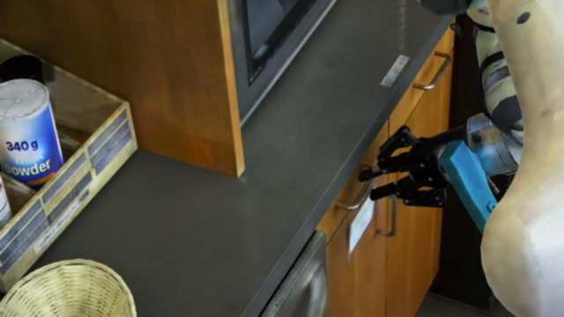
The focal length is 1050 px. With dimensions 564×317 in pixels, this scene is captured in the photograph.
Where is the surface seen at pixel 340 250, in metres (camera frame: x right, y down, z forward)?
(0.089, 0.140, 1.593)

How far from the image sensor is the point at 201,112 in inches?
53.65

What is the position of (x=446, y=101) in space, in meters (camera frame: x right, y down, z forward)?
(0.303, -0.105, 1.933)

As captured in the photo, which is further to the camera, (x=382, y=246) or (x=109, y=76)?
(x=382, y=246)

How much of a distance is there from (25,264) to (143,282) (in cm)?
14.9

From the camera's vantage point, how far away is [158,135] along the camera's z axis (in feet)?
4.707

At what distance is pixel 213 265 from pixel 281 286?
9.2 centimetres

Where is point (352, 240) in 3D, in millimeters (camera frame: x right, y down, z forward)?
(111, 128, 1634)

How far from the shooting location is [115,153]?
141.5cm

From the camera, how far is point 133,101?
55.66 inches

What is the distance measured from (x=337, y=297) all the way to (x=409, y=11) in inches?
18.57

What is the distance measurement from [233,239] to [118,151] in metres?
0.217

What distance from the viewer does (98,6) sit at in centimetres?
132.6

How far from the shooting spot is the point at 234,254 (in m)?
1.310

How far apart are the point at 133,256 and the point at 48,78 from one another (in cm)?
30.4

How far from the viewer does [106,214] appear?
137.6 cm

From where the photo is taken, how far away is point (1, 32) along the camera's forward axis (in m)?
1.452

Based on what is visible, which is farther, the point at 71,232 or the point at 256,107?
the point at 256,107

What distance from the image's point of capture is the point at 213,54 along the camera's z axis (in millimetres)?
1284

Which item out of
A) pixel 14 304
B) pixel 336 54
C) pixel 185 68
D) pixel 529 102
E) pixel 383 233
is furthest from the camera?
pixel 383 233

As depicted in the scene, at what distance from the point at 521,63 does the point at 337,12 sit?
888 mm

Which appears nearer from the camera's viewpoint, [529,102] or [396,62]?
[529,102]

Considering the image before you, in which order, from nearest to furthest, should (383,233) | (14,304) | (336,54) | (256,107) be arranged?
(14,304)
(256,107)
(336,54)
(383,233)
